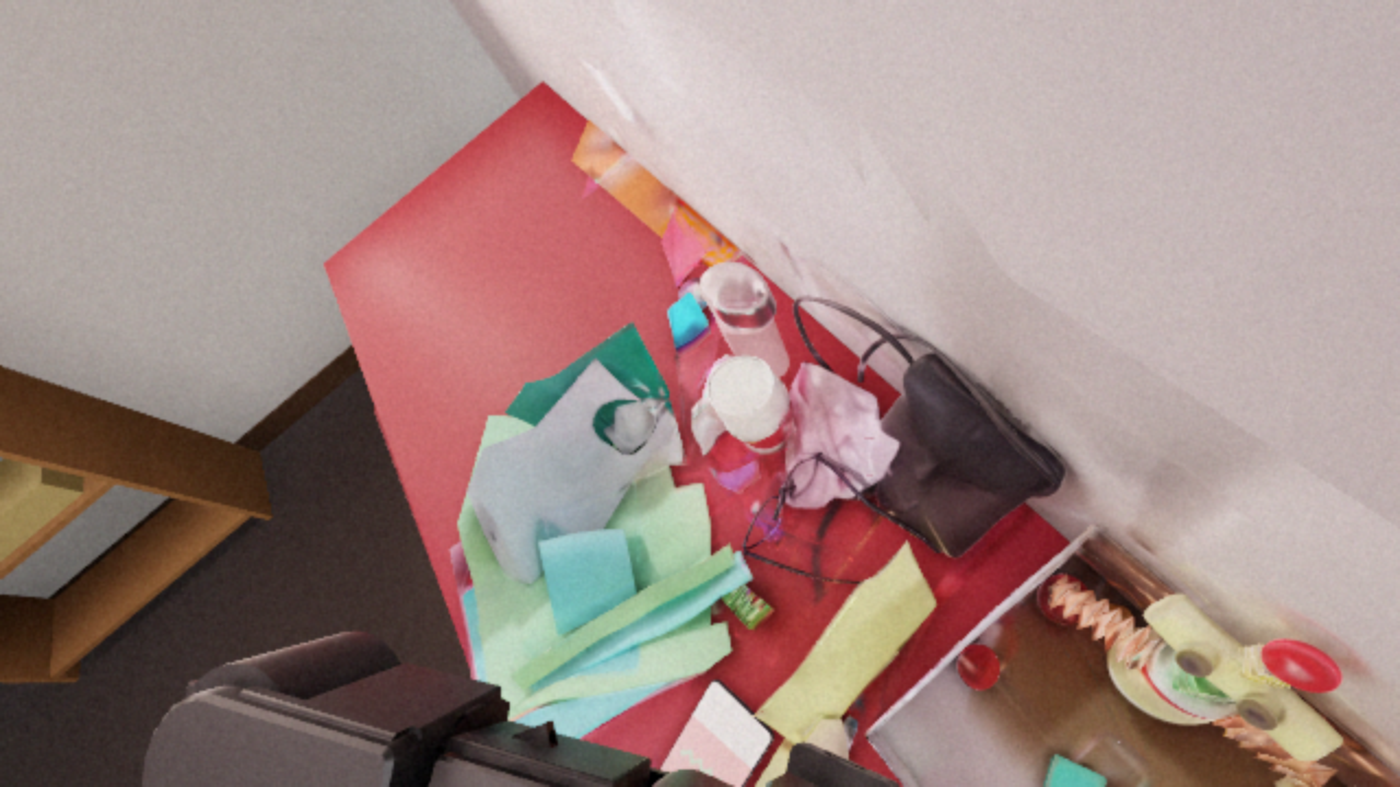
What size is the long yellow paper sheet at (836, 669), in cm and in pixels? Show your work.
Actual span ≈ 21.1 cm
Edge pixels: (783, 735), (919, 568)
Span in the image = √((919 - 783)² + (735 - 568)²) = 215 px
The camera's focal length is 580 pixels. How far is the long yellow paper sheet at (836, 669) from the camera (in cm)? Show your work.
Depth = focal length · actual span / span in the image = 580 · 21.1 / 215 = 56.9 cm
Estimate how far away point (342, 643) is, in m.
0.395
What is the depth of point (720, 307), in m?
0.611
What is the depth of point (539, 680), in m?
0.671
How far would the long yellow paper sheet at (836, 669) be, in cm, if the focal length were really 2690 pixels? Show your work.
Depth = focal length · actual span / span in the image = 2690 · 21.1 / 215 = 264.0 cm
